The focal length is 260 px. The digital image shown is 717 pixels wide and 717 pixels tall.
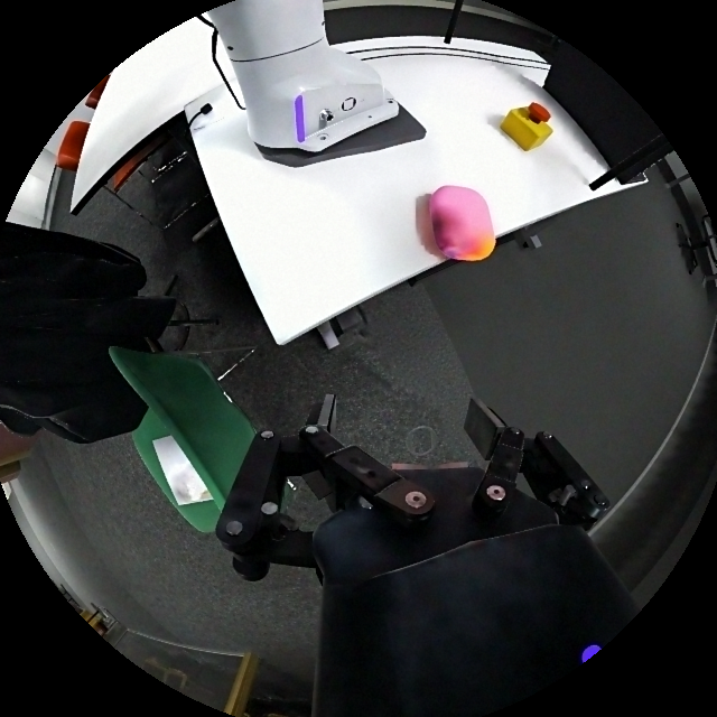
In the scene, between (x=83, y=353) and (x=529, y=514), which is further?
(x=83, y=353)

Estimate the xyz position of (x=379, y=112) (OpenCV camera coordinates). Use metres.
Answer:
(0.029, -0.346, 0.251)

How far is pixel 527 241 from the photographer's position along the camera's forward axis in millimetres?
970

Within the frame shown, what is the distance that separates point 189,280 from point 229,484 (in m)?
1.075

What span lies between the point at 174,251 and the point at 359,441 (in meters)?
1.304

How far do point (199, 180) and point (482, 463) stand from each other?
2.072m

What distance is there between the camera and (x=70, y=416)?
297 mm

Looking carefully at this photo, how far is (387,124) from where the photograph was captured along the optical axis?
0.905 feet

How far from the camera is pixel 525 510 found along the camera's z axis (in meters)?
0.064

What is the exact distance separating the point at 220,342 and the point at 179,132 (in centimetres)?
85.2

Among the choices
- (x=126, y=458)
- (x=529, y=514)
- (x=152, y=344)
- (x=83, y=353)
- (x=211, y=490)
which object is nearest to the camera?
(x=529, y=514)

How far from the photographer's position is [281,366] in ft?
3.434

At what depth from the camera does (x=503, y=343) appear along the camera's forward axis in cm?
105.7

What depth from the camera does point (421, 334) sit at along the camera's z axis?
1.051 metres

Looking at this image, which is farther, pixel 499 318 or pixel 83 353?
pixel 499 318

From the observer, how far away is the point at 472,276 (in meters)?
1.048

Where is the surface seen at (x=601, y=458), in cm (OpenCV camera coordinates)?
(158.0, 65.3, 108.5)
